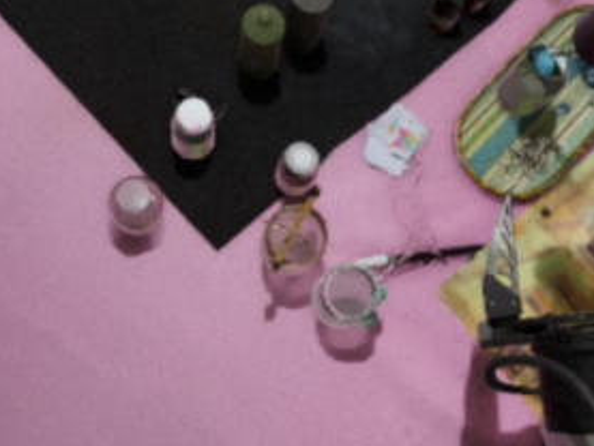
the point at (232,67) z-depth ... 85.6 centimeters.
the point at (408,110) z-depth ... 86.9 centimeters.
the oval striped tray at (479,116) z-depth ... 87.0 centimeters.
